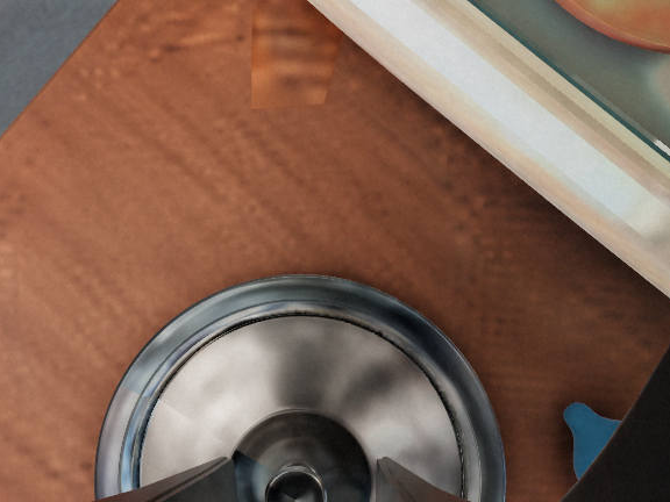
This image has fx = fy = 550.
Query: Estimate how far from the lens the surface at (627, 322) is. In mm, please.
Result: ~136 millimeters
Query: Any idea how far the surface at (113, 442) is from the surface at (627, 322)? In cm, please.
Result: ~12.9 centimeters
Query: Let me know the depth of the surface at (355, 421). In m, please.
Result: ~0.131 meters
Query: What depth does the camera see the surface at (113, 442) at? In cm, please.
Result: ~13.4 centimeters
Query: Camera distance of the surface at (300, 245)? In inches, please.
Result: ~5.4 inches
